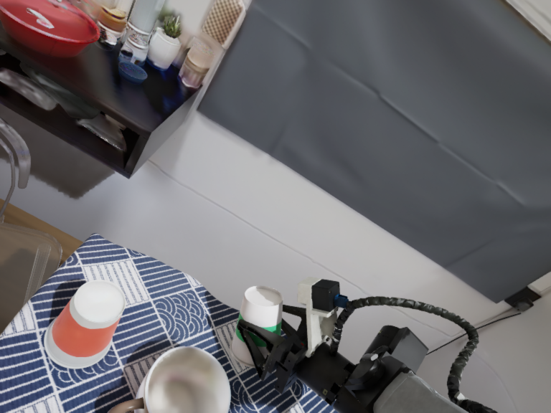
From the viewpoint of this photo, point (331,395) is 0.430 metres away.
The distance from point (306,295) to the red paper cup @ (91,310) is 0.245 metres.
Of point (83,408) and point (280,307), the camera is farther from point (280,307).
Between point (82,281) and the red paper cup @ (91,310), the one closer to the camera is the red paper cup @ (91,310).
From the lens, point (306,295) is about 0.445 metres away.
